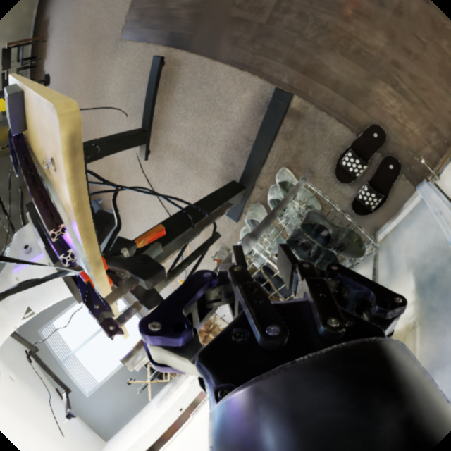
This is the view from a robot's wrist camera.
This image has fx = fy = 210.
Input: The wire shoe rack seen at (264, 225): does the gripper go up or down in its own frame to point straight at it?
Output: Down
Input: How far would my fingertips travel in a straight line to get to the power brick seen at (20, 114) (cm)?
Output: 44.6 cm
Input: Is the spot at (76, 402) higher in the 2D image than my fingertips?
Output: No
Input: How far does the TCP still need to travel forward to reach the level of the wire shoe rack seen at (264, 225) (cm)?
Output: 28.3 cm
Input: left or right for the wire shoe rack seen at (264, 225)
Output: Right
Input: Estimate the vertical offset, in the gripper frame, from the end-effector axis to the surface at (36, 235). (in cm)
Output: Down by 2.6 cm
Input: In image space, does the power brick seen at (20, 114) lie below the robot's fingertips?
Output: No
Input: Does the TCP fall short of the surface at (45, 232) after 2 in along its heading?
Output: Yes
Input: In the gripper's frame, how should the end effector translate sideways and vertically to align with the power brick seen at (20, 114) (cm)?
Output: Left by 38.4 cm, up by 20.2 cm
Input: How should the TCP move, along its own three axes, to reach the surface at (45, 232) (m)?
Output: Left by 0.352 m, down by 0.020 m, forward by 0.122 m
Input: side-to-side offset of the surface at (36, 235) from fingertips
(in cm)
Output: Left by 38.4 cm
